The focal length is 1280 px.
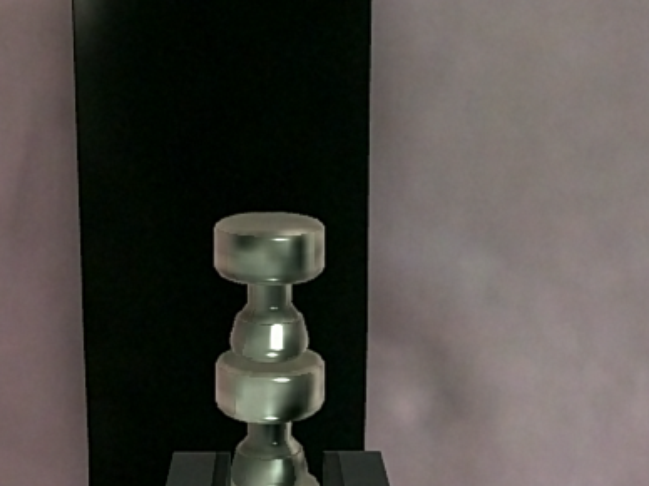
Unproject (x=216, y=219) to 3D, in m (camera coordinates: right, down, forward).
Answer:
(-0.017, -0.004, 0.205)

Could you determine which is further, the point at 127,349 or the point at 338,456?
the point at 127,349

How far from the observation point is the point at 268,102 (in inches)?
7.93

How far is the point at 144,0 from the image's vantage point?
19.8cm

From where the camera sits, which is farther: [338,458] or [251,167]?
[251,167]

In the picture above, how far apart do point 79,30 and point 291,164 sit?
39mm

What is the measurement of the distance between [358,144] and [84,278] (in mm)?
49

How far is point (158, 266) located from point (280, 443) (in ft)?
0.20

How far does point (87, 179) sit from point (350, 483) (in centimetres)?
8.2

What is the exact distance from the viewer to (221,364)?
14.9cm

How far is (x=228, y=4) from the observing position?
0.20 meters

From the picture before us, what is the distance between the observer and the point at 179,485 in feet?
0.46

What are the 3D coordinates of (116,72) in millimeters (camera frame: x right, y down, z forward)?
(-33, -27, 200)

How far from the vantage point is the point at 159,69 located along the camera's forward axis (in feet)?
0.66

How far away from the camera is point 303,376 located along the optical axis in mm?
147

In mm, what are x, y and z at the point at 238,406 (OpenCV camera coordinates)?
(-10, 19, 147)

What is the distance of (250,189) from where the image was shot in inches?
8.03

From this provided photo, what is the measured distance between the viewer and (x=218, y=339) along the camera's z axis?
0.21m

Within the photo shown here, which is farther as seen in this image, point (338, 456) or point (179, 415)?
point (179, 415)

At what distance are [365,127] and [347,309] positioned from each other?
30mm
